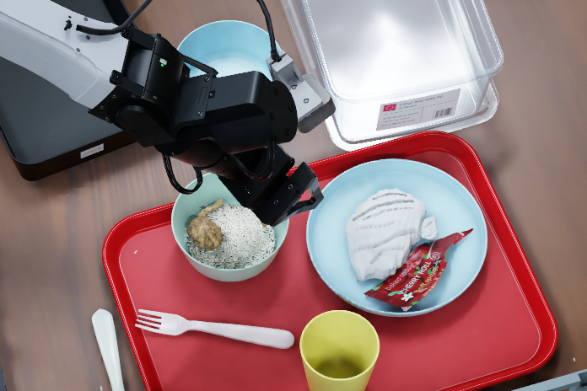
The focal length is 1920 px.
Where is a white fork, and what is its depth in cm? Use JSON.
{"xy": [287, 340], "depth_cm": 191.8}
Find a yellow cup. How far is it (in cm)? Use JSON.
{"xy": [347, 338], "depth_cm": 187.7}
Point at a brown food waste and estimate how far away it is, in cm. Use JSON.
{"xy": [199, 231], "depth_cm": 194.8}
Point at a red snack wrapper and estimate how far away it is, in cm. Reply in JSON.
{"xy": [402, 285], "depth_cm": 194.2}
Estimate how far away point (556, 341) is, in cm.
190.5
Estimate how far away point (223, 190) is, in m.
1.987
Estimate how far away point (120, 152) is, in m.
2.044
